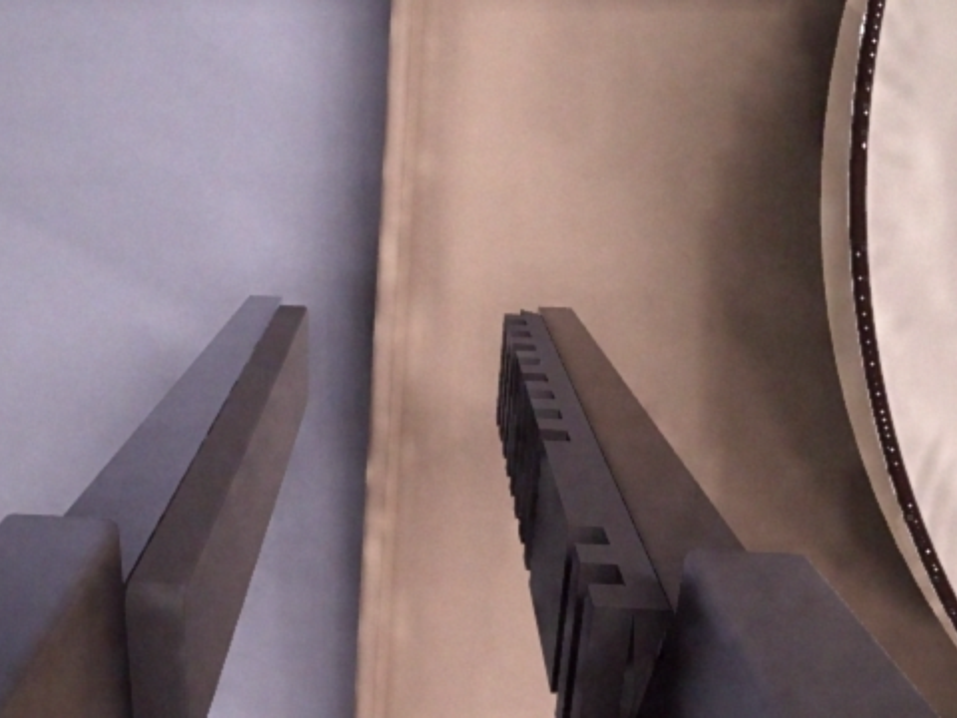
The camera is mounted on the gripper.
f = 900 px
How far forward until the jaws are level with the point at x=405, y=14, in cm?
1.6 cm
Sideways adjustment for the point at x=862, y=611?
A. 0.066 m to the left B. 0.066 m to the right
B. 0.066 m to the right
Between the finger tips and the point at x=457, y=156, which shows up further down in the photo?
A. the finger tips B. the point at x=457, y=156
A. the finger tips
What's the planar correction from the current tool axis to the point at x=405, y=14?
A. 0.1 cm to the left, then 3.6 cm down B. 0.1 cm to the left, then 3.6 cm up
B. 0.1 cm to the left, then 3.6 cm up
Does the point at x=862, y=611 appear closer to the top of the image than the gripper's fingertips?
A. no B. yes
A. no
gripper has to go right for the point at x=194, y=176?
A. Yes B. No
B. No
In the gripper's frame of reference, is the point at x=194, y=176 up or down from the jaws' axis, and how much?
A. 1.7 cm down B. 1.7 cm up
B. 1.7 cm up
